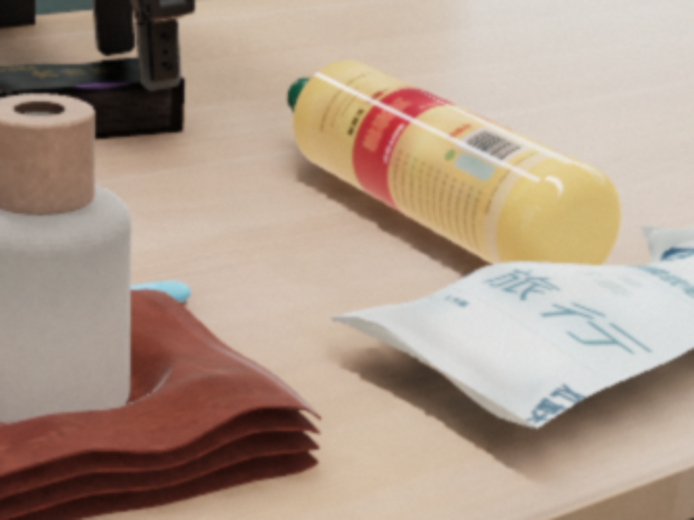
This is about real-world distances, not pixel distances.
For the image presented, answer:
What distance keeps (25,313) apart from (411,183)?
260 mm

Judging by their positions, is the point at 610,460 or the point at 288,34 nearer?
the point at 610,460

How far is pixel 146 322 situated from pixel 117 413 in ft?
0.294

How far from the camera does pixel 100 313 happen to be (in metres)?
0.520

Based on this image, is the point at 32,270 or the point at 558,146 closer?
the point at 32,270

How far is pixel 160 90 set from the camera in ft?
2.801

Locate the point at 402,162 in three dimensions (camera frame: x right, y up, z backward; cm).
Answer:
(2.7, 4.6, -72.7)

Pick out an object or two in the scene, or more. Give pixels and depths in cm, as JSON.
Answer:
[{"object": "yellow bottle", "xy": [516, 220], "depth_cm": 66.2}, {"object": "white packet", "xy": [506, 347], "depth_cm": 56.5}]

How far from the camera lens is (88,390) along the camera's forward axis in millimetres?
527

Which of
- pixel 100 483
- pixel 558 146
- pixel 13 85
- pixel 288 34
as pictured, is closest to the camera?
pixel 100 483

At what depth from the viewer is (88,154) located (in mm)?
513

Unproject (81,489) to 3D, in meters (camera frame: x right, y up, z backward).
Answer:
(-0.085, -0.074, -0.487)

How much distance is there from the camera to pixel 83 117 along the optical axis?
0.508 meters

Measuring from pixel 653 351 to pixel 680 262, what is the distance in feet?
0.274

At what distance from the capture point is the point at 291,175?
0.816 meters

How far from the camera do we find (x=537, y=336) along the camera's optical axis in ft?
1.871

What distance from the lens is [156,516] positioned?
494 mm

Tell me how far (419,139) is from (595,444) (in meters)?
0.213
